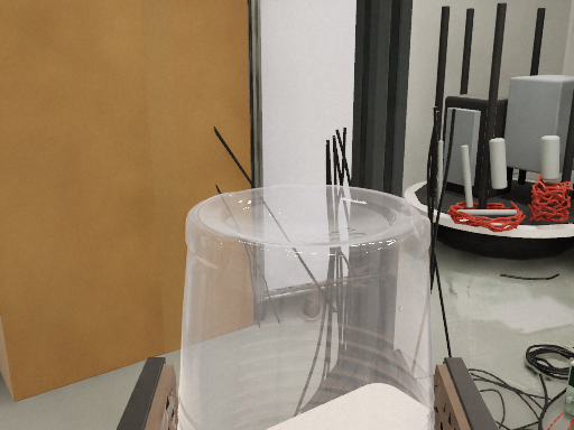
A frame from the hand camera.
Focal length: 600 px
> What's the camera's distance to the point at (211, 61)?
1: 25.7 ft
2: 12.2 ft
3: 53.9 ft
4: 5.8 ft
4
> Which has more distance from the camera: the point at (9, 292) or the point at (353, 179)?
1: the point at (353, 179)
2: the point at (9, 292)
2
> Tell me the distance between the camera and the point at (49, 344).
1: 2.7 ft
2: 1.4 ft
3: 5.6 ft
3
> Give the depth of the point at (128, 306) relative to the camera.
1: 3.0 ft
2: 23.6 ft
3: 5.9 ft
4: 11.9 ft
3
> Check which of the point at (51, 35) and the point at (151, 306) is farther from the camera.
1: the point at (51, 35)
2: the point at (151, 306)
2
